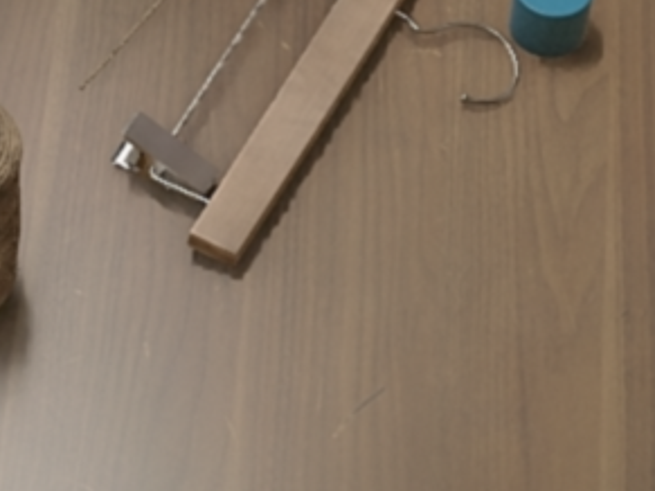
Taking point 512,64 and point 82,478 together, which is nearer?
point 82,478

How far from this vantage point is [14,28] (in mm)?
2228

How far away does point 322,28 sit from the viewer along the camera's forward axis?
221.8 cm

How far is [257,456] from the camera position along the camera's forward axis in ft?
6.826

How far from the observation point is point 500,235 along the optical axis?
216.8 centimetres

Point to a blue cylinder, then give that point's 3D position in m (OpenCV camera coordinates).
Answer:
(539,19), at (0.106, -0.113, 2.216)

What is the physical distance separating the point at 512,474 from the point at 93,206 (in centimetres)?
25.1

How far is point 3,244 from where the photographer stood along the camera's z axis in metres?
2.080

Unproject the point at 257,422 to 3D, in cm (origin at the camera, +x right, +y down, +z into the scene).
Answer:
(-3.3, 8.3, 209.2)

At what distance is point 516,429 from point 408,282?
98mm

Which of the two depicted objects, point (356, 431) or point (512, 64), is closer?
point (356, 431)

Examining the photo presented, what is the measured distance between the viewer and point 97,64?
2217mm

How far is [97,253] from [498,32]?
0.246 metres

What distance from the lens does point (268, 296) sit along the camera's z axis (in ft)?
7.011

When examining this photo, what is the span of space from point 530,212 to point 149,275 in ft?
0.629

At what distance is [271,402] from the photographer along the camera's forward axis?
2.100m

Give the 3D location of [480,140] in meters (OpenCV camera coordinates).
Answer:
(0.076, -0.052, 2.203)
